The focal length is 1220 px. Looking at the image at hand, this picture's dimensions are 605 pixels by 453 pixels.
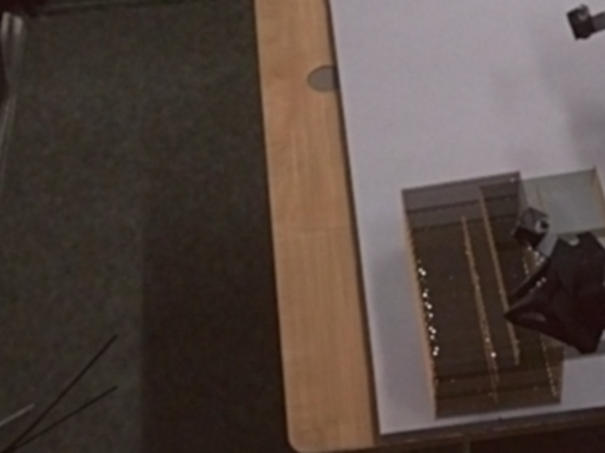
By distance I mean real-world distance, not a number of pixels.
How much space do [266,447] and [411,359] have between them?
2.251 feet

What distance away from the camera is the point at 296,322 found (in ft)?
4.52

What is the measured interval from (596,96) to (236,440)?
2.686 feet

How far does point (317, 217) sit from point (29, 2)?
138.4 centimetres

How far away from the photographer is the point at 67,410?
79.69 inches

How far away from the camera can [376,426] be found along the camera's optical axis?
1282mm

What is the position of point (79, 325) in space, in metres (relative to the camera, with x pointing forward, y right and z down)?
(2.130, -0.386, 0.172)

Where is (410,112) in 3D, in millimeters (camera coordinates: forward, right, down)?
(1534, 137, -144)

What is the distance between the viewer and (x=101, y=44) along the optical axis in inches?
101.89

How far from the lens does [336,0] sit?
168.6 centimetres

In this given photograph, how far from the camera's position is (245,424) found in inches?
77.37

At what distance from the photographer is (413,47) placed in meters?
1.61

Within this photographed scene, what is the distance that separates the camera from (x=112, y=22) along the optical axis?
262.8 cm

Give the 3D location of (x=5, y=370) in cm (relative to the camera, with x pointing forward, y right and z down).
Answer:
(208.9, -50.3, 24.4)

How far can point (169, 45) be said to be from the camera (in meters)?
2.56
